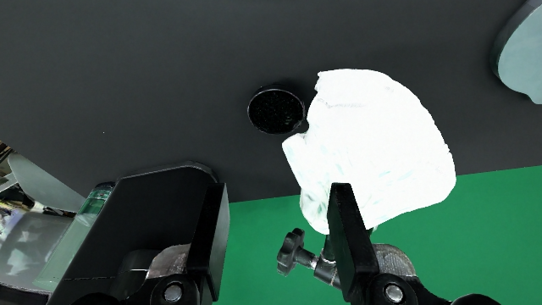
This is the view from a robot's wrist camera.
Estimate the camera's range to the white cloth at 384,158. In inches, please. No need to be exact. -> It's about 9 inches away.
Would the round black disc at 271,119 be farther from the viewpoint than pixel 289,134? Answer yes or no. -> No.
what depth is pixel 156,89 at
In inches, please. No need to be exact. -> Somewhere near 17 inches.
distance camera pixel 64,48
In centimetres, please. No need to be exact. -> The camera is 38 centimetres from pixel 64,48.
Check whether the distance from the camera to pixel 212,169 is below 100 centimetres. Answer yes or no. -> Yes.
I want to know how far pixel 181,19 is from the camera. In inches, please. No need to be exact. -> Around 13 inches.
